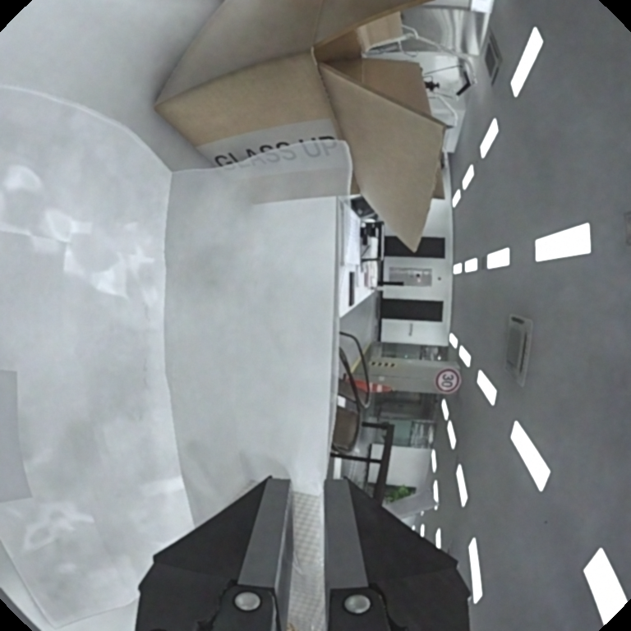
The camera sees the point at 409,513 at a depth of 938 millimeters.
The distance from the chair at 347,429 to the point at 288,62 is 1654 millimeters.
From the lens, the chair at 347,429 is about 1556 millimeters away.
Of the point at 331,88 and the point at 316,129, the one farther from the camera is the point at 316,129.
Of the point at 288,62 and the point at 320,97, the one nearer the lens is the point at 288,62.
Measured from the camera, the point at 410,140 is 102 millimeters away.
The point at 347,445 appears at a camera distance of 1435 millimeters.
